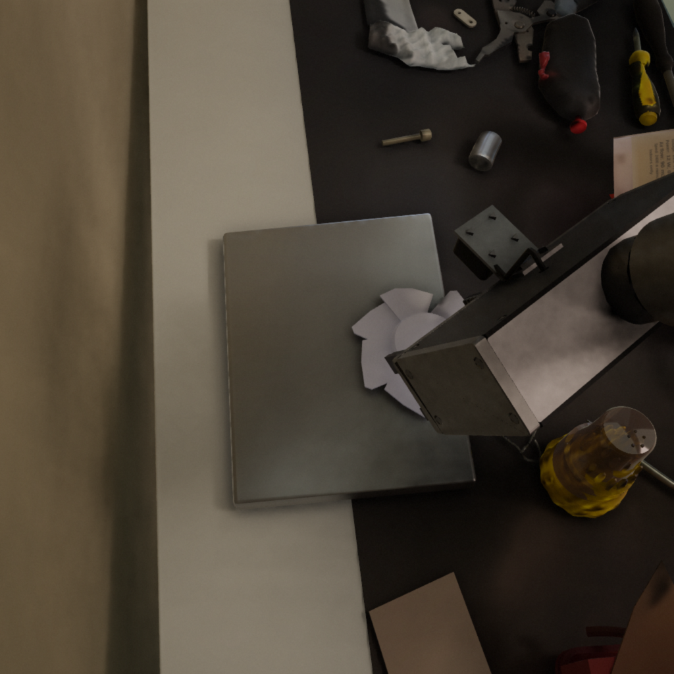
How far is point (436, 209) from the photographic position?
0.59m

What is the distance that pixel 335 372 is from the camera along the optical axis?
49.8cm

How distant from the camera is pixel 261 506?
0.46 metres

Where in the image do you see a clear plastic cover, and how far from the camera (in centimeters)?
(602, 443), 42.0 centimeters

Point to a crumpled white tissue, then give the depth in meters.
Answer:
(390,14), 0.676 meters

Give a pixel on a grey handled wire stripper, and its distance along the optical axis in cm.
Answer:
(550, 12), 68.4 cm

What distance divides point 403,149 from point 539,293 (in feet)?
1.12

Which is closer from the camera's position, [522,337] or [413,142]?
[522,337]

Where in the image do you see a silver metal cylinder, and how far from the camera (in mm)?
(480, 151), 592 mm

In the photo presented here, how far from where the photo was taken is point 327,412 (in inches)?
19.09

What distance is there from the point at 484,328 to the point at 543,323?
0.075ft

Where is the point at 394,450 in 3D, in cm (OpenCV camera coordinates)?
(3.6, 7.1, 47.4)

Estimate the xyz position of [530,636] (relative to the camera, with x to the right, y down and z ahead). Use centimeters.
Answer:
(11.3, 17.5, 44.4)

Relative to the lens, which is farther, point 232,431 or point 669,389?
point 669,389

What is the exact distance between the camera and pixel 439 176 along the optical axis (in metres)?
0.60

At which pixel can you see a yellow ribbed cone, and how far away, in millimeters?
(549, 479), 478 millimeters

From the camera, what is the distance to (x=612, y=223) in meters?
0.34

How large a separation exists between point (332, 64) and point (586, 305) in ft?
1.39

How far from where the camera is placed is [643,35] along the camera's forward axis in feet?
2.28

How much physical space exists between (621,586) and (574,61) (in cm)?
41.7

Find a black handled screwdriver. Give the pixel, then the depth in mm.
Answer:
(651, 22), 677 mm

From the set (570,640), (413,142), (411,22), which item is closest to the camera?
(570,640)

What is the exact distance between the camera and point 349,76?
2.122ft
